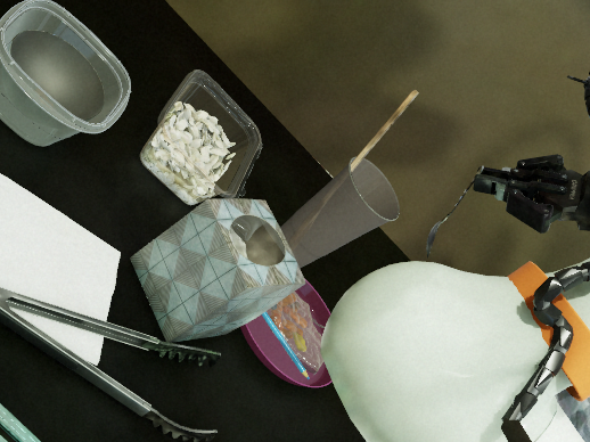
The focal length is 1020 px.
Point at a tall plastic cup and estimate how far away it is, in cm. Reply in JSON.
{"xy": [350, 195], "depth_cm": 131.3}
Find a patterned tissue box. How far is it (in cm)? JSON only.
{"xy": [199, 263], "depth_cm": 111.7}
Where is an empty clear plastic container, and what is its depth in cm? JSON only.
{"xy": [9, 97], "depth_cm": 110.1}
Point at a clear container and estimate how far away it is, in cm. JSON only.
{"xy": [198, 86], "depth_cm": 138.4}
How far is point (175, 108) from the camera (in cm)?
136.7
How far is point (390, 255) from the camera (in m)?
1.668
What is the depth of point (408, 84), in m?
1.557
